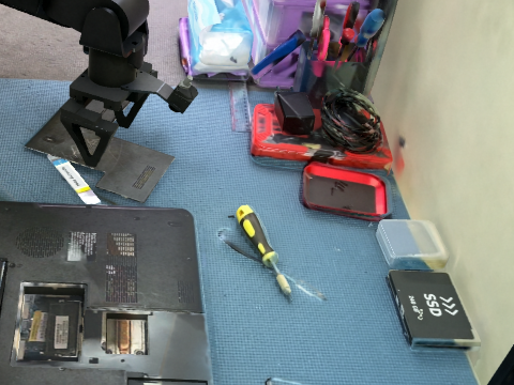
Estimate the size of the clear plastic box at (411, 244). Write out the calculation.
Real span ≈ 7.1 cm
Endpoints: (380, 244), (444, 244)
Span in the image = 444 − 380 = 64 px
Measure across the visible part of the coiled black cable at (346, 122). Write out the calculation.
Real span ≈ 7.4 cm
Endpoints: (321, 122), (380, 122)
Span in the image = 380 − 321 = 59 px
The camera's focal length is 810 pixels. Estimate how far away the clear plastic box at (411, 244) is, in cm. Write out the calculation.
Distance = focal length × real span / span in the image = 810 × 7.1 / 64 = 89.9 cm
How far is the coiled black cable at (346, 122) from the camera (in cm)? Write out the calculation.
Distance = focal length × real span / span in the image = 810 × 7.4 / 59 = 101.6 cm
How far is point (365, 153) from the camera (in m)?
1.03
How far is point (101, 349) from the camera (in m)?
0.74
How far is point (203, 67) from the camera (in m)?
1.20
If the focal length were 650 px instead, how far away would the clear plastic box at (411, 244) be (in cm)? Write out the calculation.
Distance = focal length × real span / span in the image = 650 × 7.1 / 64 = 72.1 cm
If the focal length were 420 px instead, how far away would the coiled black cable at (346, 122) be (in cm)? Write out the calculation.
Distance = focal length × real span / span in the image = 420 × 7.4 / 59 = 52.7 cm
